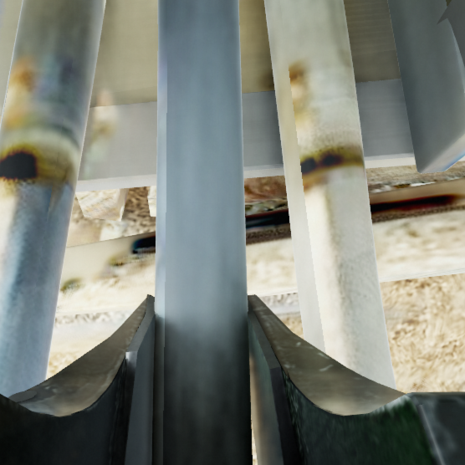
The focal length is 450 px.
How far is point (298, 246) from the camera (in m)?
0.20
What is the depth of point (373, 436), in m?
0.04
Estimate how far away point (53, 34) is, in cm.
19.3
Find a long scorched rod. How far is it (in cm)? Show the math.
Pixel: (346, 271)
Opposite edges: (284, 173), (364, 162)
Size in pixels = √((364 − 284)² + (173 − 162)²) = 81 px
True size ≈ 3.4 cm
Distance = focal length × true size ÷ size in pixels = 450 × 3.4 ÷ 81 = 18.9 cm
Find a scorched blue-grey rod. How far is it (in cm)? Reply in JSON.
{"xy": [27, 252], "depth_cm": 17.1}
